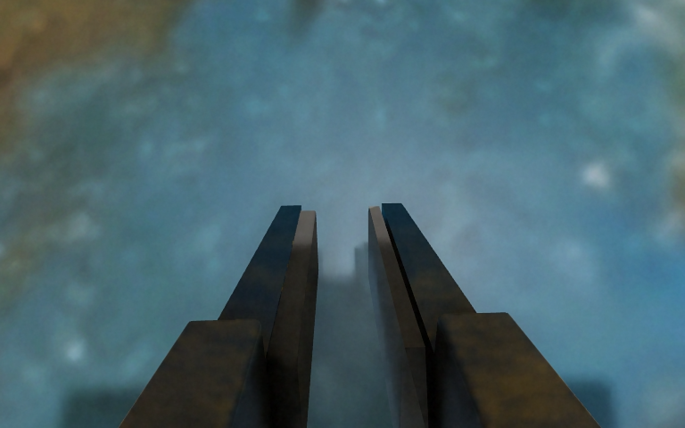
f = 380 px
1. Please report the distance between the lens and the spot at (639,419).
10.9 cm.
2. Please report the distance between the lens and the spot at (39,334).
12.0 cm.
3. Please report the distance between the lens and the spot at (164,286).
12.1 cm.
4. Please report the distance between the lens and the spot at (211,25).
13.7 cm.
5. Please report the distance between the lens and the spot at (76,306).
12.1 cm.
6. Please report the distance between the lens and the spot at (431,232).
12.1 cm.
